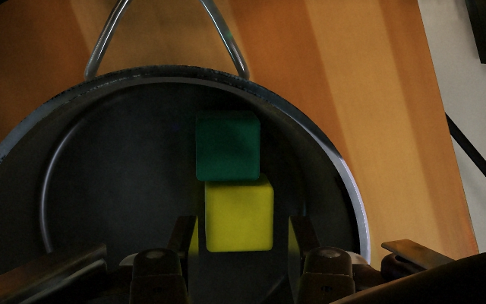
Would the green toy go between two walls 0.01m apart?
no

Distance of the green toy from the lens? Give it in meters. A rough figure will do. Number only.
0.20

